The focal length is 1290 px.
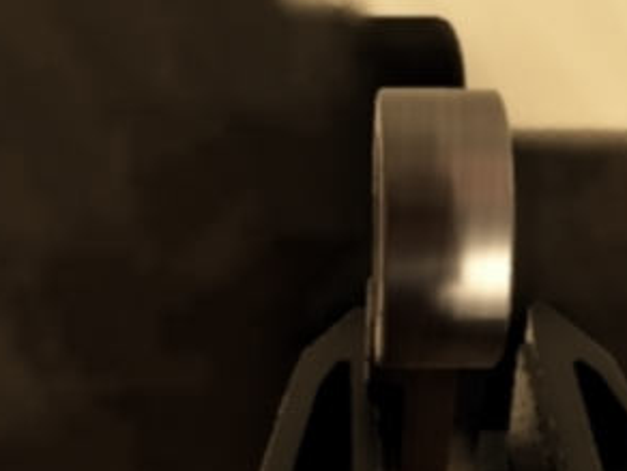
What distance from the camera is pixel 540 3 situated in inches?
4.04

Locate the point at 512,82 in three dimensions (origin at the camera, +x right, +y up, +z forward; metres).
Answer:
(0.017, 0.013, 0.107)

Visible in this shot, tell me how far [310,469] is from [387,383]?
12 mm

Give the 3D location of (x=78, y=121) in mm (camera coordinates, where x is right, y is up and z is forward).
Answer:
(-20, 10, 112)

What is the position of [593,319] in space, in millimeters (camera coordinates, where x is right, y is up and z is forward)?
(27, -8, 125)

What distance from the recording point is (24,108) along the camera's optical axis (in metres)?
0.11

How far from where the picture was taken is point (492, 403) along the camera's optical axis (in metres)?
0.13

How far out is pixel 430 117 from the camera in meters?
0.09

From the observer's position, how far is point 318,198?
0.381ft

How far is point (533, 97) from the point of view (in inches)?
4.27

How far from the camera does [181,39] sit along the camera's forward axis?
106 mm

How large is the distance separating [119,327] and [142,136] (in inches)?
0.93

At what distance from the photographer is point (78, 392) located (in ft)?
0.44

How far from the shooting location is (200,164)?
0.11 m
